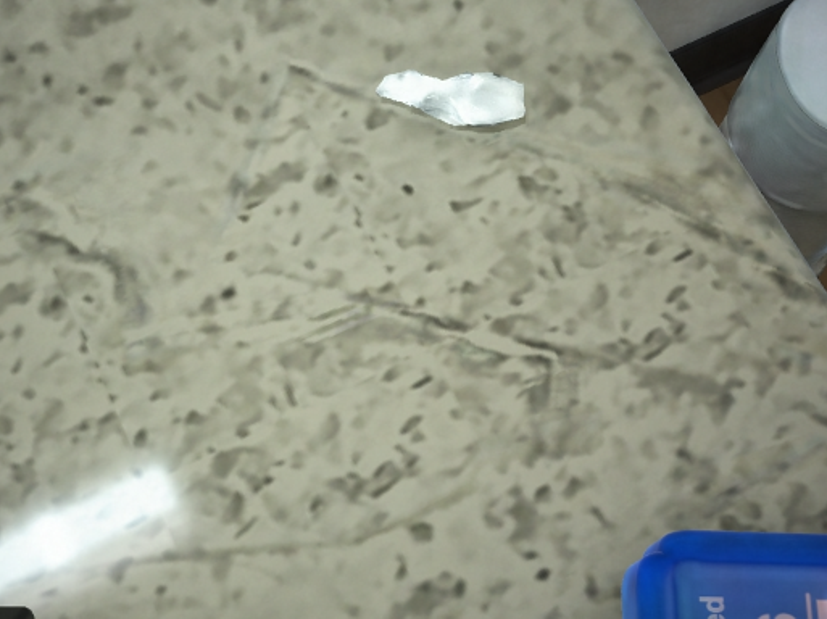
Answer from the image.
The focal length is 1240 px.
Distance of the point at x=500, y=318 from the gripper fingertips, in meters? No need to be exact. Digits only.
0.10
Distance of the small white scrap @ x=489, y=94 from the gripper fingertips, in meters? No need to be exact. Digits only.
0.13
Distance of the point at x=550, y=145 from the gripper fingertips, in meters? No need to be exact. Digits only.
0.13
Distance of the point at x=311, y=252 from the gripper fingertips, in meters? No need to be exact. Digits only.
0.11
